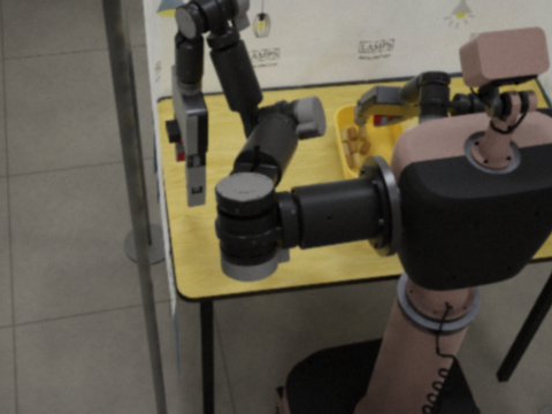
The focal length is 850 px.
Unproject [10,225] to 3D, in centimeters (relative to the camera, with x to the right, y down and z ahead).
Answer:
(-87.0, 6.2, 280.0)

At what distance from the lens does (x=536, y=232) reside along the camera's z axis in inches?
54.41

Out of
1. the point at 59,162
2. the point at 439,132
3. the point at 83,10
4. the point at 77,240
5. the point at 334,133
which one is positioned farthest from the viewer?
the point at 83,10

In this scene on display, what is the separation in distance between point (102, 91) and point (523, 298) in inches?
66.96

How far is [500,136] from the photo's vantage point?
1.281 meters

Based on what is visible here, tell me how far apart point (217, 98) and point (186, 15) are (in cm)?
75.7

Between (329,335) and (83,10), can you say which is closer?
(329,335)

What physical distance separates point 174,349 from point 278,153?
4.328 feet

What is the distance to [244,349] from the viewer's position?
100.82 inches

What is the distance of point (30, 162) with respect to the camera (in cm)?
297.3

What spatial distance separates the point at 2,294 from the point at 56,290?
0.533ft

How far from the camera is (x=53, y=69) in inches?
128.68

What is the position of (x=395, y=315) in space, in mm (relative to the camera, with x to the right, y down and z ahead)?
(241, 220, 1709)

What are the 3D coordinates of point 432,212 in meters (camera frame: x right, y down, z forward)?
(0.240, 0.008, 1.290)

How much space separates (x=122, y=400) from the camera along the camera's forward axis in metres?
2.438

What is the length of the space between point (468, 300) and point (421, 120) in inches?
14.27

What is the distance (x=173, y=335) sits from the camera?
8.458ft

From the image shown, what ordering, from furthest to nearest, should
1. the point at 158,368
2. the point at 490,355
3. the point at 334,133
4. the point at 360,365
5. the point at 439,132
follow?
the point at 490,355 → the point at 360,365 → the point at 334,133 → the point at 158,368 → the point at 439,132

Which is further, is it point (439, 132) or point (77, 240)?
point (77, 240)

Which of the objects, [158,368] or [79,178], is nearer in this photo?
[158,368]

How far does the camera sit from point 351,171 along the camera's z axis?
195.3 cm

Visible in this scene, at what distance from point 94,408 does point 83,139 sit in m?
1.048

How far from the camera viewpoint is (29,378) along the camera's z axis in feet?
8.090
